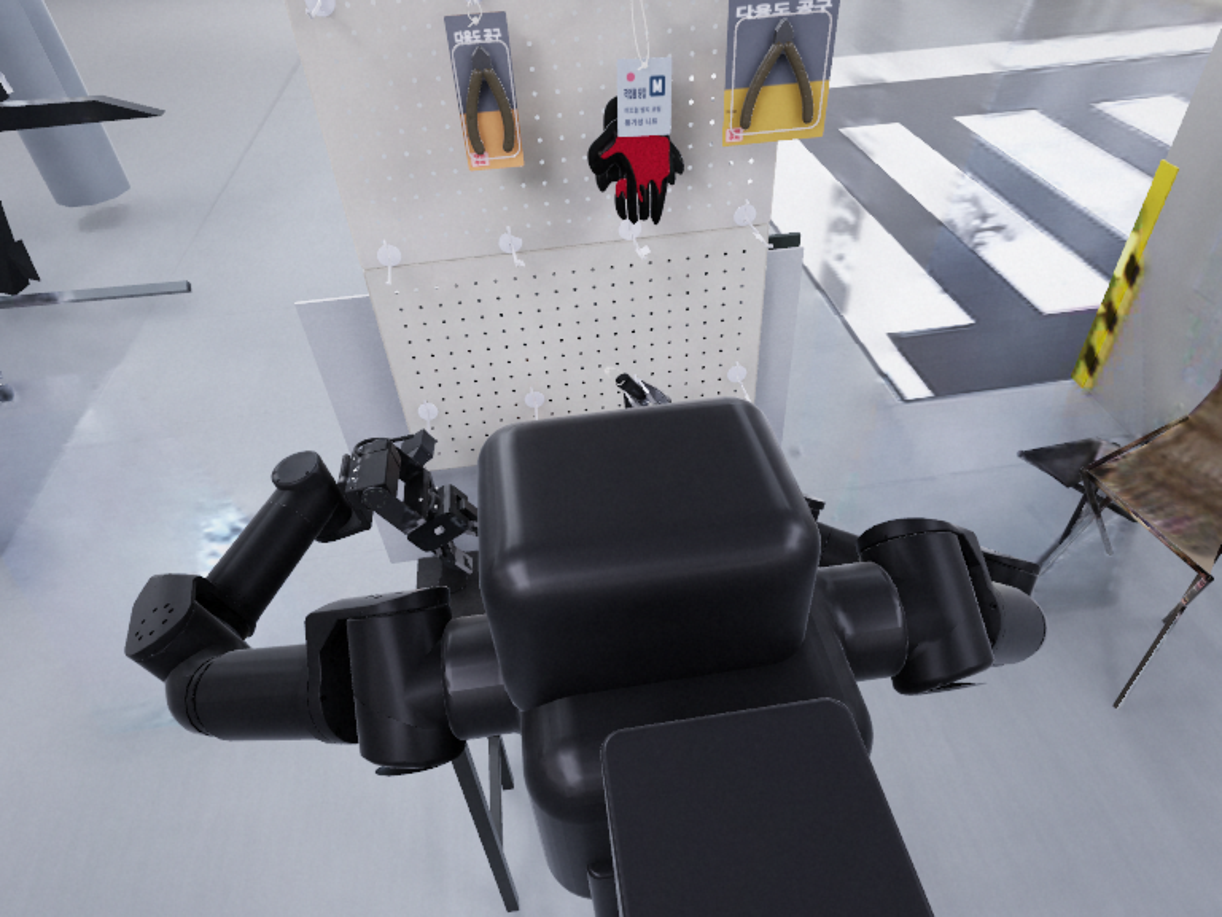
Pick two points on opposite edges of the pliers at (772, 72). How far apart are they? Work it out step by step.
Actual span ~ 13.2 cm
Edges: (725, 70), (830, 75)
Apparent span = sqrt((830 - 725)**2 + (75 - 70)**2) = 105 px
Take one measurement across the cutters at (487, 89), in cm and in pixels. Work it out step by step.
Actual span ~ 6.8 cm
Edges: (456, 93), (515, 86)
Apparent span = sqrt((515 - 456)**2 + (93 - 86)**2) = 59 px
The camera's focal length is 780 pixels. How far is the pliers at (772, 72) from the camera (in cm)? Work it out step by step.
Distance from the camera = focal length * actual span / apparent span = 780 * 13.2 / 105 = 98.1 cm
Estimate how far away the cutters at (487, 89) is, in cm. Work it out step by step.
Distance from the camera = focal length * actual span / apparent span = 780 * 6.8 / 59 = 89.9 cm
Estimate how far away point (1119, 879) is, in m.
1.863
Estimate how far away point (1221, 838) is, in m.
1.921
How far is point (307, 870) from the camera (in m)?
1.965
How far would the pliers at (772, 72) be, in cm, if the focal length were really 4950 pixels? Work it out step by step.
Distance from the camera = focal length * actual span / apparent span = 4950 * 13.2 / 105 = 622.3 cm
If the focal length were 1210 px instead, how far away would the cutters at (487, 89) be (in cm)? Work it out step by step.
Distance from the camera = focal length * actual span / apparent span = 1210 * 6.8 / 59 = 139.5 cm
